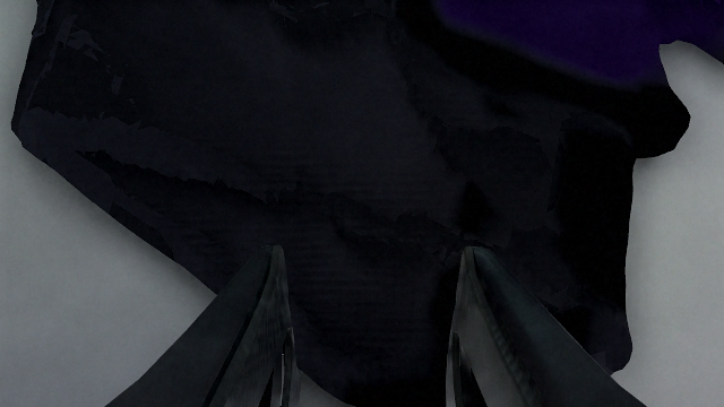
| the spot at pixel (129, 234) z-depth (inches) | 5 |
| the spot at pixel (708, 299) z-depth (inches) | 5 |
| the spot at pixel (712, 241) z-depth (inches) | 5 |
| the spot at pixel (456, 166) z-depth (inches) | 5 |
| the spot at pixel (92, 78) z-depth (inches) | 5 |
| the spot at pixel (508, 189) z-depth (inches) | 5 |
